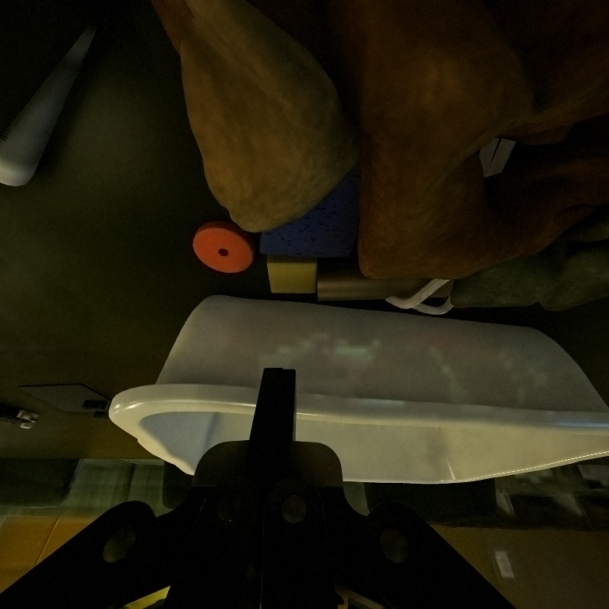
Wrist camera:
Q: In this picture, the orange disc near (x=225, y=238) is left of the gripper or right?
A: left
Q: In this picture, the white cord near (x=405, y=301) is left of the gripper or right?
A: right
Q: In this picture, point (x=66, y=296) is left of the gripper or right?
A: left
Q: In this picture, point (x=378, y=224) is left of the gripper or right?
A: right
Q: In this picture, point (x=308, y=275) is left of the gripper or right?
A: right
Q: Could you tell me how far to the left or right the yellow block near (x=305, y=278) is from the fingers? [cm]
A: 0.9 centimeters to the right
